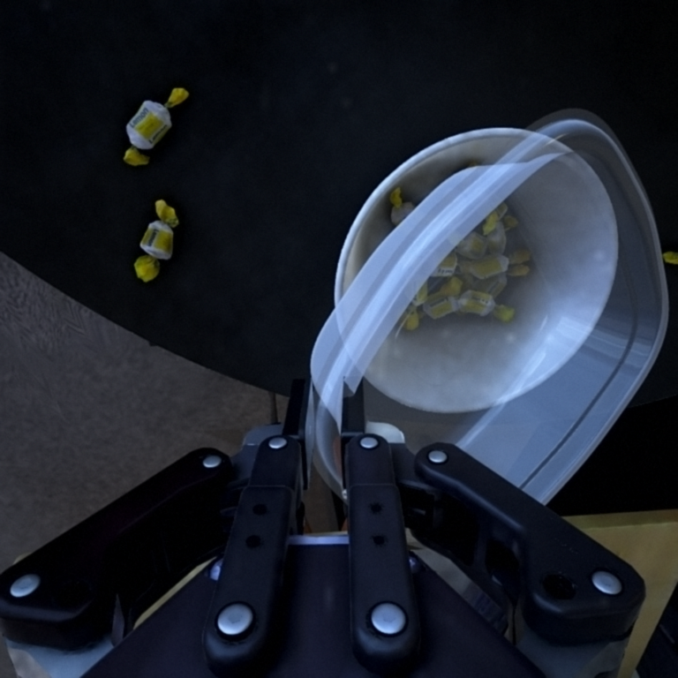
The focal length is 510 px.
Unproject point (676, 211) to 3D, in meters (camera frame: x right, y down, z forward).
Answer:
(0.242, -0.091, 0.364)

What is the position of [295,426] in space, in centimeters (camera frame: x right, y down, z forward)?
(-1.3, 2.6, 15.3)

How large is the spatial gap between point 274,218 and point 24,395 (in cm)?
107.8

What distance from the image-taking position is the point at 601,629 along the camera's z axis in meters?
0.095

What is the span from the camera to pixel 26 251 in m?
0.309

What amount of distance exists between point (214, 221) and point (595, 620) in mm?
285

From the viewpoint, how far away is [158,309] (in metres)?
0.337

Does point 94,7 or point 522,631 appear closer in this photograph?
point 522,631

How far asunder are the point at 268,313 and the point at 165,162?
0.373 ft

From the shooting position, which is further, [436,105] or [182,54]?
[436,105]

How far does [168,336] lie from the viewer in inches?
13.65

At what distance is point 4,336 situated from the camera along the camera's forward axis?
1079mm

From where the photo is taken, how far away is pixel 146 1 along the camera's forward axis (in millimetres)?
264

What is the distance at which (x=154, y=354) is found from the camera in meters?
1.151

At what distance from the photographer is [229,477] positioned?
134mm

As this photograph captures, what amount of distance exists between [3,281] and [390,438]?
112.7 centimetres

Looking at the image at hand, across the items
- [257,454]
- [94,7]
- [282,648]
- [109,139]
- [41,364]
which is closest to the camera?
[282,648]
